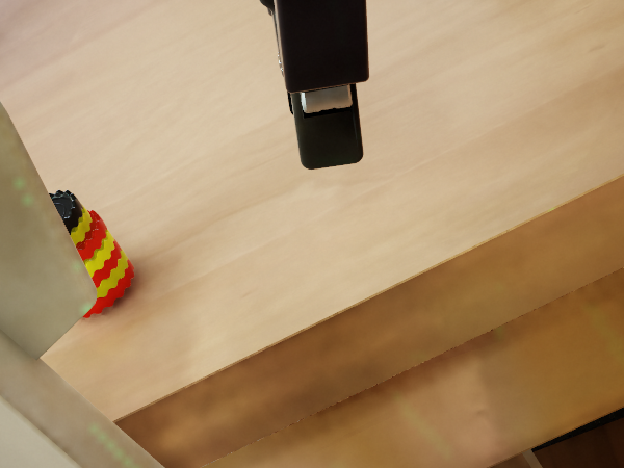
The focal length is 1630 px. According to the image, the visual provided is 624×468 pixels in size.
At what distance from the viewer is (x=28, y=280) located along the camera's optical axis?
1.522ft

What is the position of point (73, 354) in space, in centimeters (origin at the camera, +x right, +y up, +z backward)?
(-9.1, -4.6, -62.4)

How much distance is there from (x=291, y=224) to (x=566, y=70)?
11.7 cm

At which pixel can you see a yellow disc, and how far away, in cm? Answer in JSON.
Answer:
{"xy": [104, 284], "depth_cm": 63.0}

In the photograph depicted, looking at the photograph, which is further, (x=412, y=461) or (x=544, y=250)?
(x=412, y=461)

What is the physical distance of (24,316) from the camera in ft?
1.539

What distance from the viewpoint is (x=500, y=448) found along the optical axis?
62.1cm

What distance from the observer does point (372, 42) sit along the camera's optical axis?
27.18 inches

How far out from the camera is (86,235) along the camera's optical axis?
629mm

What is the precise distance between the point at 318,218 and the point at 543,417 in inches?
4.44

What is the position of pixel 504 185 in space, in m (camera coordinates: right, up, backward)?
(0.067, 0.017, -0.566)

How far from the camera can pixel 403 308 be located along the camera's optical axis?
0.560m

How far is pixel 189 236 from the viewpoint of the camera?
0.646 m

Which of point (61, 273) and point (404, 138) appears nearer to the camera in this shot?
point (61, 273)

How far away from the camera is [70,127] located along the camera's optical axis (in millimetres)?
777

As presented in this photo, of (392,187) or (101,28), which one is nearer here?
(392,187)

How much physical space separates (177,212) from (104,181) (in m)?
0.065

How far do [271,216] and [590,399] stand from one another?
0.139 meters
